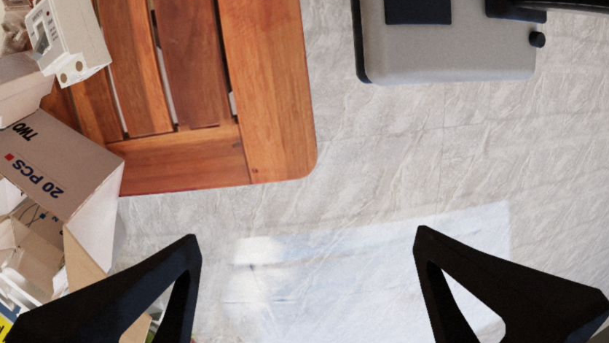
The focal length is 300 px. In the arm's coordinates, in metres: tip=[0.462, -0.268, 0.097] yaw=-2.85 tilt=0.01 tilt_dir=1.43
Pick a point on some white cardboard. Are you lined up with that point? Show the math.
White cardboard: pixel (2, 196)
Spot straight below the gripper: (303, 132)
Offset right in the picture ≈ -0.230 m
Offset up in the picture ≈ -0.004 m
Picture right, in the arm's axes = (cos(yaw), sin(yaw)) = (cos(-2.85), sin(-2.85)) = (-0.958, -0.287)
Picture up, in the arm's axes = (-sin(yaw), cos(yaw)) = (0.287, -0.958)
Move = offset right × picture right + offset up × picture up = -0.230 × (-0.958, -0.287) + (-0.004) × (0.287, -0.958) = (0.219, 0.070) m
New position = tip + move = (0.462, -0.268) + (0.219, 0.070) = (0.681, -0.198) m
Length of the move = √(0.219² + 0.070²) = 0.230 m
Lined up (within 0.02 m)? 0.230 ≥ 0.02, so no
